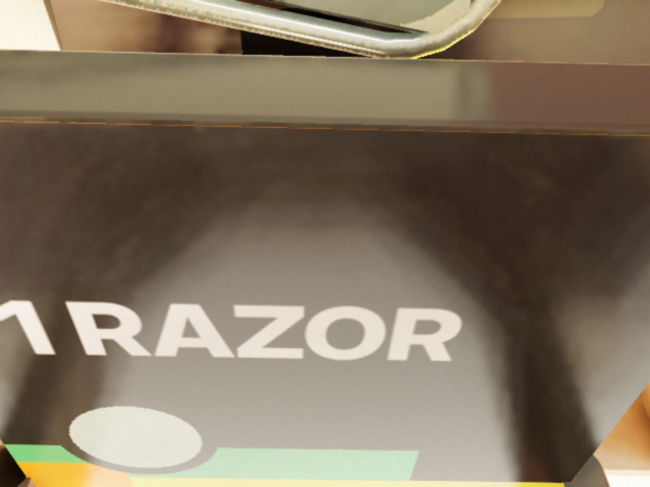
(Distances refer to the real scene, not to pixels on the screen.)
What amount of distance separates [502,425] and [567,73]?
0.044 meters

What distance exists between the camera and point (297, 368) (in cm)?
6.6

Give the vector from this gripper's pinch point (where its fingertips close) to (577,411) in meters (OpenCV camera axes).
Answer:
(0.034, -0.011, -0.031)

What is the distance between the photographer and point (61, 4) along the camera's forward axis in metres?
0.097

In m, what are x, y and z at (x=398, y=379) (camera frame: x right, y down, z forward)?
(0.008, 0.015, 0.068)

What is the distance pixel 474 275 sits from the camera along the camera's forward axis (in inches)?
2.20

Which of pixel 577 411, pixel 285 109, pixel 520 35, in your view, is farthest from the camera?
pixel 520 35

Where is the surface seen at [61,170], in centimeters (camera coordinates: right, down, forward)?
(-2.0, -0.5, 4.7)

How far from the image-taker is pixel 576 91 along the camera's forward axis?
4.8 centimetres

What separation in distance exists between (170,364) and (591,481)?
0.200 feet

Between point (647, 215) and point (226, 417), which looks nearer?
point (647, 215)

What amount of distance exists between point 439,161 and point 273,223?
0.014 metres

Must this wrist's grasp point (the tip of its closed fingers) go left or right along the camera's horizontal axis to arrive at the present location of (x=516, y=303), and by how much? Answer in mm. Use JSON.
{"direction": "right", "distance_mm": 22}

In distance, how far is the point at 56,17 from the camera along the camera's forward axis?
0.098 metres

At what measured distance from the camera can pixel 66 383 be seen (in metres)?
0.068

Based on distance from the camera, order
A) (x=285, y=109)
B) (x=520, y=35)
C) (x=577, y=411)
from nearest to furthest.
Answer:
(x=285, y=109) < (x=577, y=411) < (x=520, y=35)

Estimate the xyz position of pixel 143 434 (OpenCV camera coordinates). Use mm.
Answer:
(-22, 24, 77)

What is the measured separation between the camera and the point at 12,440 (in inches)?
3.06

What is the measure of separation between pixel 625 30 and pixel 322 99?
0.251 feet

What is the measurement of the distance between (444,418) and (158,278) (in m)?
0.039

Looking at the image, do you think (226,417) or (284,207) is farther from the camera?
(226,417)

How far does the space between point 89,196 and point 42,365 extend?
0.087 ft

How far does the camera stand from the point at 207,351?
64 mm

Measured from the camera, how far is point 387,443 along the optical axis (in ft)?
0.259

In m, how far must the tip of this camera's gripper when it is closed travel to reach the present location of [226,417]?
0.033
